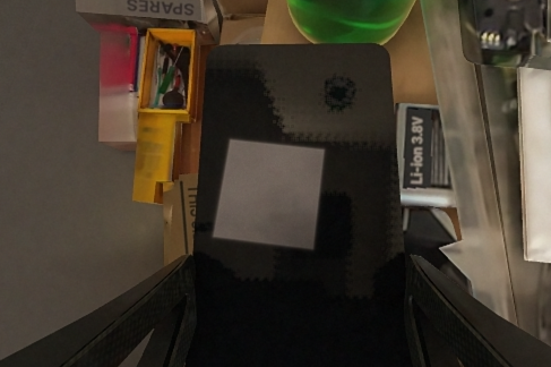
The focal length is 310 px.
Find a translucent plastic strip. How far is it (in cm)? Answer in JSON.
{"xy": [476, 229], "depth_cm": 12.6}
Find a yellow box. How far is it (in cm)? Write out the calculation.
Position in the image: (168, 68)
Opposite edges: (156, 203), (175, 28)
Size in pixels = sqrt((175 - 156)^2 + (203 - 28)^2) = 176 px
Real size ≈ 46.5 cm
Depth = focal length * real size / size in pixels = 310 * 46.5 / 176 = 81.9 cm
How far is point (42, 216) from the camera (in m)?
0.859
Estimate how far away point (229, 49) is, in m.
0.122
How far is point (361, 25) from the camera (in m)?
0.137
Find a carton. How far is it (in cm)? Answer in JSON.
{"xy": [181, 10], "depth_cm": 80.8}
